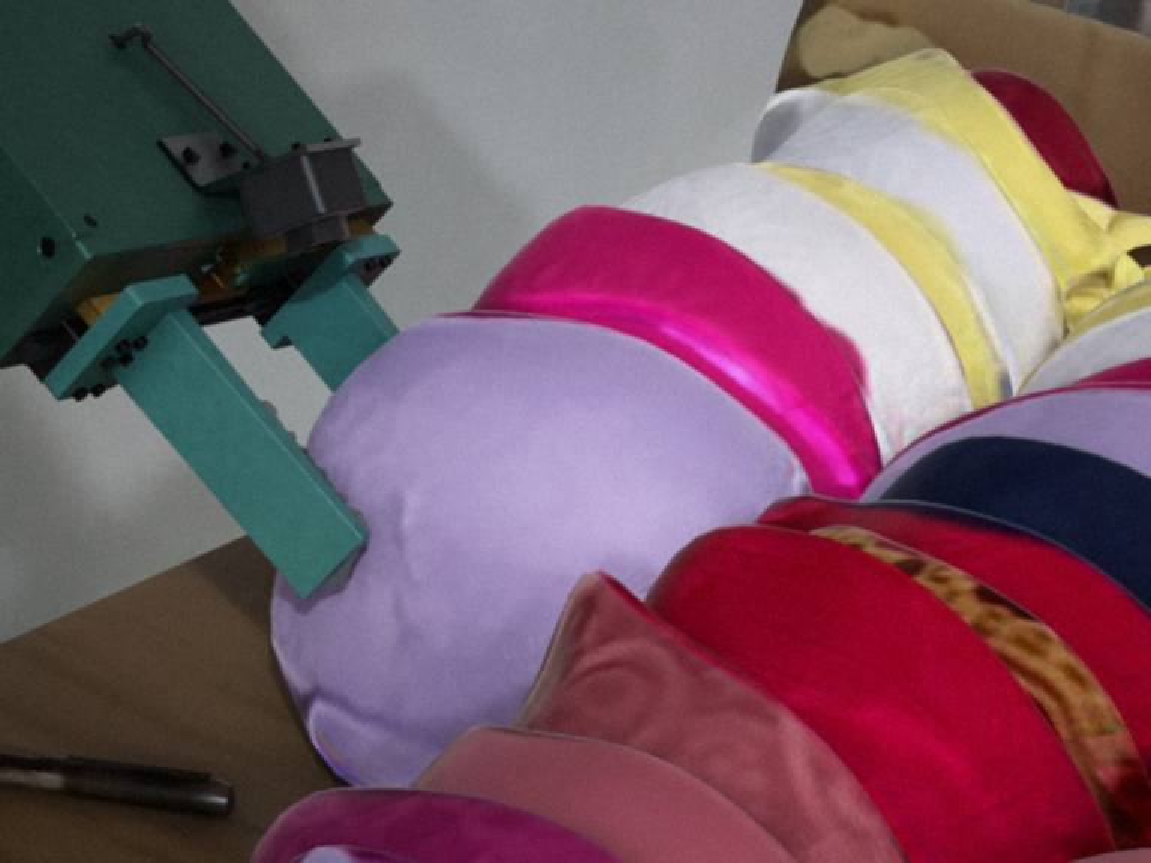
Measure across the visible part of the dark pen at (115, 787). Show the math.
Actual size ≈ 1.1 cm
Opposite edges: (113, 804), (120, 761)
Size in the image = √((120 − 113)² + (804 − 761)²) = 44 px
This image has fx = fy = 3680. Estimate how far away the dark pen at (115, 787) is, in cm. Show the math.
Depth = focal length × actual size ÷ size in the image = 3680 × 1.1 ÷ 44 = 92.0 cm
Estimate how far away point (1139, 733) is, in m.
0.84
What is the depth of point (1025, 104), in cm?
110.5
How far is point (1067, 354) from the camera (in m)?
0.98
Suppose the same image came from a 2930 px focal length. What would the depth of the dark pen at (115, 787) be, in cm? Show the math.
Depth = focal length × actual size ÷ size in the image = 2930 × 1.1 ÷ 44 = 73.3 cm
